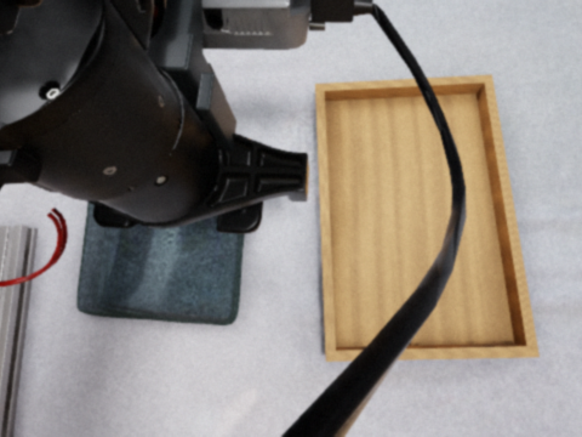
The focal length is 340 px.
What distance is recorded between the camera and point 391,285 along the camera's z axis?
285 millimetres

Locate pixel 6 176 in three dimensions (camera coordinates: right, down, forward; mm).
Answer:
(-72, -11, 90)

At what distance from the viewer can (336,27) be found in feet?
1.170

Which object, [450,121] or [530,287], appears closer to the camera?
[530,287]

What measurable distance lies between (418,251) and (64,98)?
0.270 meters

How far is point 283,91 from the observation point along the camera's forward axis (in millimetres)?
346

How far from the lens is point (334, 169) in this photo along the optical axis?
31.2 centimetres

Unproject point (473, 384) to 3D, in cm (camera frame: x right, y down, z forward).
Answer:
(14.9, 13.5, 27.2)

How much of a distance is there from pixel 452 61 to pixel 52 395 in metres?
0.480

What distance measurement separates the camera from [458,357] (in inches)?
9.97

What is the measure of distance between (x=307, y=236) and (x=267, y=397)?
139 millimetres

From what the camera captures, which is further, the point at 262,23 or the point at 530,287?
the point at 530,287

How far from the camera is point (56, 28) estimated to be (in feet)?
0.290

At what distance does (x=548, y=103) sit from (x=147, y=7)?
0.362 meters

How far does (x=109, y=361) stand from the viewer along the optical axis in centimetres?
30.2

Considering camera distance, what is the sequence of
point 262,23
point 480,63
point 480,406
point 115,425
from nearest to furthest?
point 262,23
point 480,406
point 115,425
point 480,63

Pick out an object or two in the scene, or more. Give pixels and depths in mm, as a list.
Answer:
- wooden tray wall (501, 174): 281 mm

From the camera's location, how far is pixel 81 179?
4.25 inches
